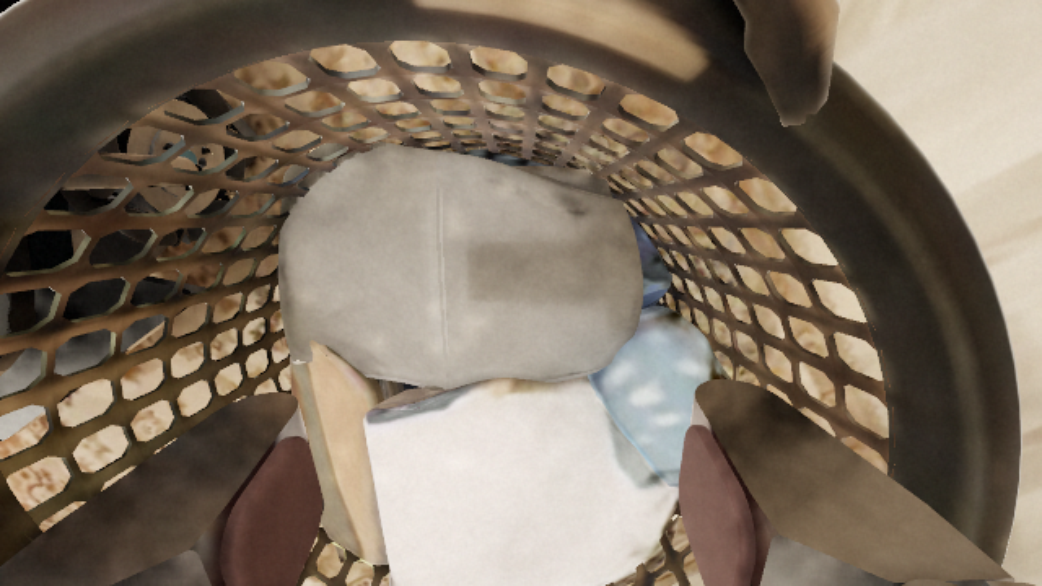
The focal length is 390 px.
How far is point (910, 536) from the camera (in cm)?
6.0
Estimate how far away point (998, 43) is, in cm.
37.0
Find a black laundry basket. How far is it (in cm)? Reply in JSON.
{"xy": [93, 88], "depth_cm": 12.2}
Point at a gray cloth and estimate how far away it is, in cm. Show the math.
Pixel: (433, 295)
Endpoints: (278, 249), (642, 295)
Apparent span = √((642 - 278)² + (295 - 249)²) = 367 px
True span ≈ 26.3 cm
Distance = focal length · true span / apparent span = 390 · 26.3 / 367 = 27.9 cm
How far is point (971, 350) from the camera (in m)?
0.130
